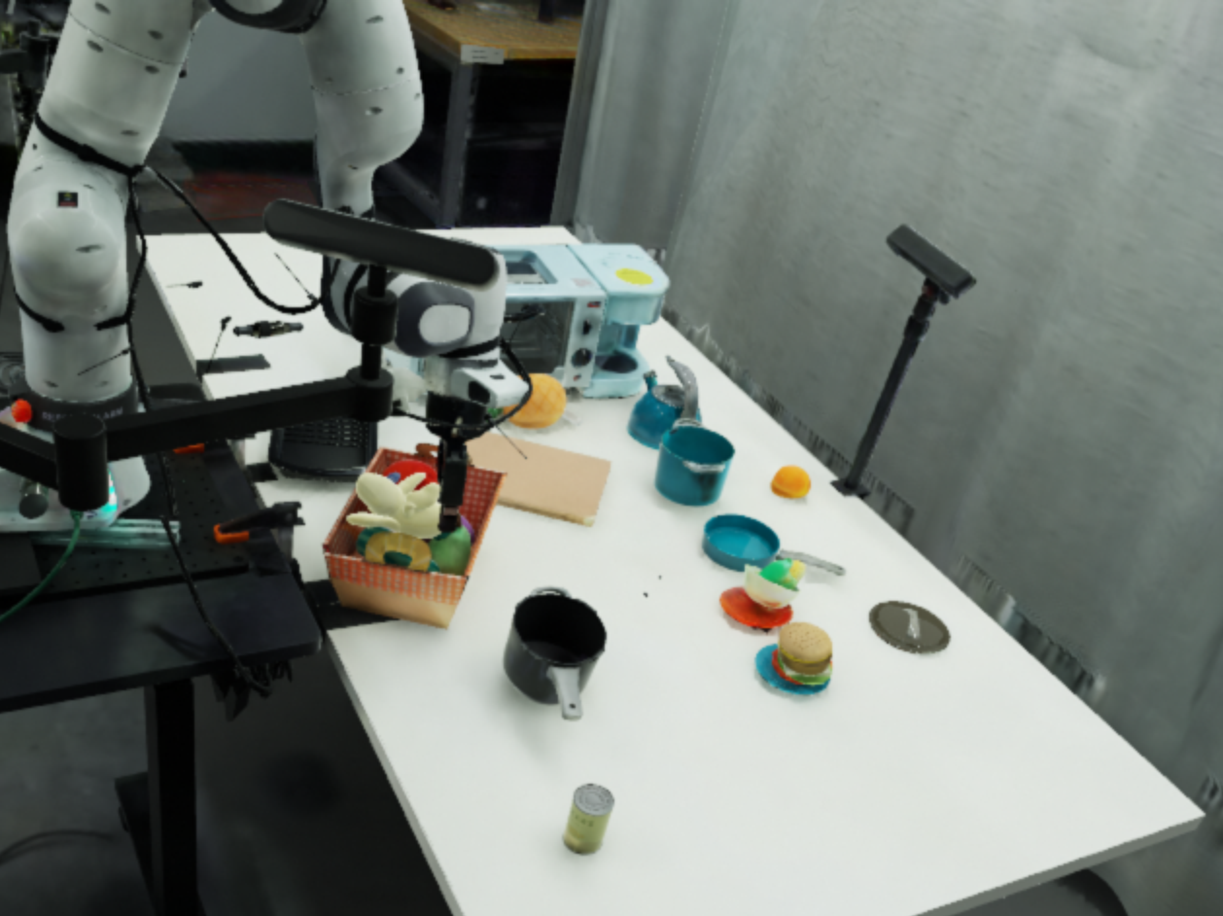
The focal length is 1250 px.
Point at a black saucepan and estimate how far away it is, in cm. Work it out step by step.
Location: (553, 633)
Opposite edges: (535, 701), (571, 595)
Apparent size = √((571 − 535)² + (701 − 595)²) = 112 px
Physical size ≈ 13.7 cm
Depth = focal length × physical size ÷ apparent size = 1250 × 13.7 ÷ 112 = 152.9 cm
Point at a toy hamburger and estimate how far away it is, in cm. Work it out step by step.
Location: (813, 650)
Opposite edges: (802, 622), (802, 684)
Apparent size = 684 − 622 = 62 px
Physical size ≈ 7.8 cm
Depth = focal length × physical size ÷ apparent size = 1250 × 7.8 ÷ 62 = 157.3 cm
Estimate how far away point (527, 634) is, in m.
1.539
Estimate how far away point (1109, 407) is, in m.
2.127
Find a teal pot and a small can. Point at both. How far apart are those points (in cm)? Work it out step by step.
Teal pot: at (693, 481), depth ≈ 186.9 cm
Small can: at (595, 802), depth ≈ 128.3 cm
Difference across the image ≈ 39.7 cm
Depth difference = 186.9 − 128.3 = 58.6 cm
Straight-line distance = √(difference across the image² + depth difference²) = √(39.7² + 58.6²) = 70.8 cm
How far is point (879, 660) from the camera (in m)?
1.664
